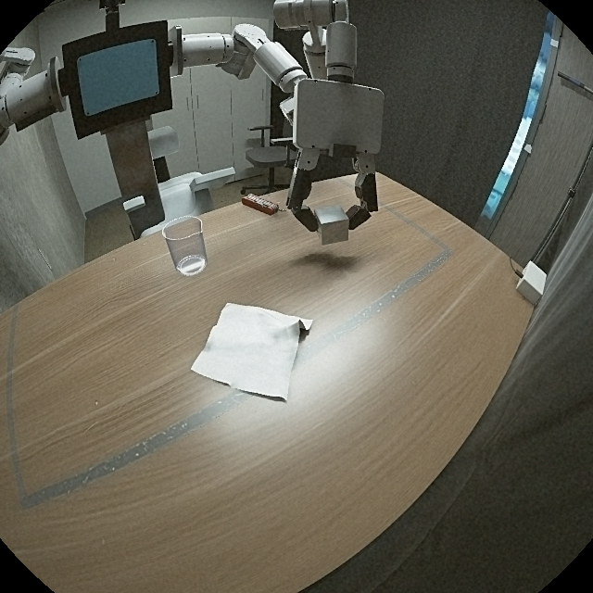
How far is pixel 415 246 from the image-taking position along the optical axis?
1.956 feet

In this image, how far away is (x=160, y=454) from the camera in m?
0.27

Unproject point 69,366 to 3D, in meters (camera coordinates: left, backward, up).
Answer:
(0.394, -0.325, -0.121)

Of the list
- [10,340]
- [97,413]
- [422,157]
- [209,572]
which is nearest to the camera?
[209,572]

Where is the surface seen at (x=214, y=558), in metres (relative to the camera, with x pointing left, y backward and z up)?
(0.095, -0.186, -0.303)

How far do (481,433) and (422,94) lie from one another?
84.18 inches

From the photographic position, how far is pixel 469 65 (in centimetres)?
98.0

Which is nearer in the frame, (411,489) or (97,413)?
(411,489)

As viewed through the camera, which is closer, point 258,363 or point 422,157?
point 258,363

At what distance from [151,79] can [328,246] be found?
65.7cm

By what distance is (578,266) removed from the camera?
10.60 inches

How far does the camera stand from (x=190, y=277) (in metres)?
0.48

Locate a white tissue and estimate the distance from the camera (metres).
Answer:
(252, 359), 0.366 metres

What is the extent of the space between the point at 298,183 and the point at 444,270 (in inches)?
15.06

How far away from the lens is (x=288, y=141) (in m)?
1.90

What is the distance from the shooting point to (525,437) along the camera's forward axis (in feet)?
0.52

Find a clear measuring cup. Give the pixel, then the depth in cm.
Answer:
(187,260), 44.9 cm

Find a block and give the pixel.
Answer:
(329,233)

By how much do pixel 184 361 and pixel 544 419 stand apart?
45.4cm

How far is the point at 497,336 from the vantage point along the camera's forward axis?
1.385 feet
